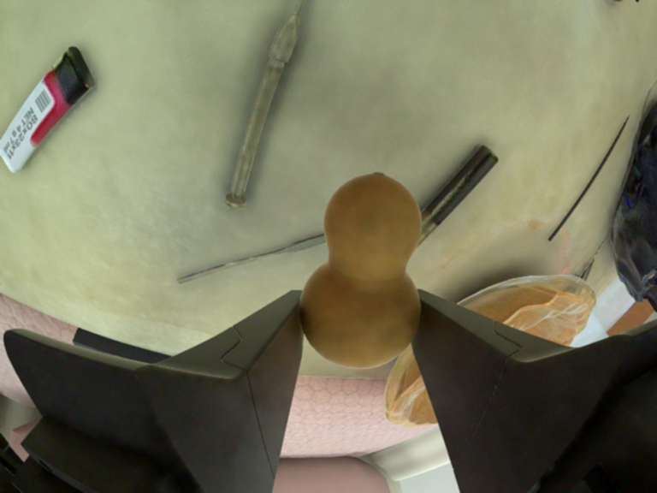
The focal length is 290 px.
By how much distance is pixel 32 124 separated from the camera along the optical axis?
7.6cm

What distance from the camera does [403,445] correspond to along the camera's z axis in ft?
3.02

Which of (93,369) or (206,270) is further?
(206,270)

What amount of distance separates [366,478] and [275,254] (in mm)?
1015

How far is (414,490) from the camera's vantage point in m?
1.24

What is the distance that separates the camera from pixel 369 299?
65 millimetres

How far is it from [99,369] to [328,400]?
1.760 feet

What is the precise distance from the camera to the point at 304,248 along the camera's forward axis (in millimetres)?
159

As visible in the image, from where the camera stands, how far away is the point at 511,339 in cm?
4.7

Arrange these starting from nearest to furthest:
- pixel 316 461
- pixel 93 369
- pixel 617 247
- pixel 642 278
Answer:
pixel 93 369
pixel 642 278
pixel 617 247
pixel 316 461

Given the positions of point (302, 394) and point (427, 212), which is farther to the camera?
point (302, 394)

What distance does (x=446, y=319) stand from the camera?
0.06 meters

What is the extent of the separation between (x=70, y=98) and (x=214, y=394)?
0.450 ft

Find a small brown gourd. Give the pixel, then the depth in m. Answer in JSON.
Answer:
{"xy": [361, 294], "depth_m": 0.066}

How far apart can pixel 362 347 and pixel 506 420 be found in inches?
1.44

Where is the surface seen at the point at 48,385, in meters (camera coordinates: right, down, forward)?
(-0.034, 0.017, 0.020)

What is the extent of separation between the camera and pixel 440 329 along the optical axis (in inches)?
2.56

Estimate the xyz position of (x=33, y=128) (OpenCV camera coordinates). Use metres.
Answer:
(-0.142, -0.057, 0.078)
